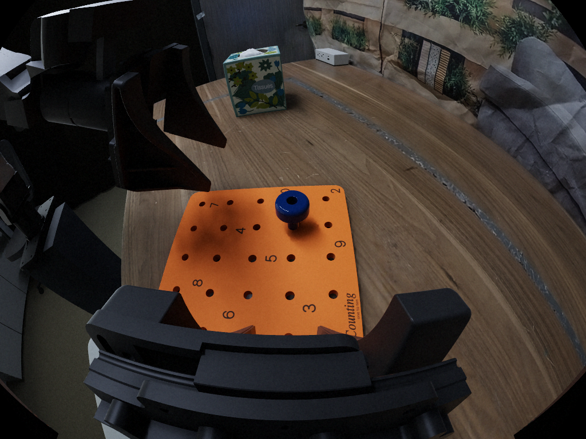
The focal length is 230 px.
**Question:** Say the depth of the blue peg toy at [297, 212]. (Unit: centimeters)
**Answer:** 21.5

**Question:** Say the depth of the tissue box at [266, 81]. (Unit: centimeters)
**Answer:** 40.5

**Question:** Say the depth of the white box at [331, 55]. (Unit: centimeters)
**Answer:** 66.9

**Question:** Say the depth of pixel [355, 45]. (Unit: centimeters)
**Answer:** 62.2

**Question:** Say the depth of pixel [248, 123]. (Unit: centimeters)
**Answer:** 43.8

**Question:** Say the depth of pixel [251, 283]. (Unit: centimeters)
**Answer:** 21.5

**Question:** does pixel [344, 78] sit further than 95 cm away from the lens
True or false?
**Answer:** false

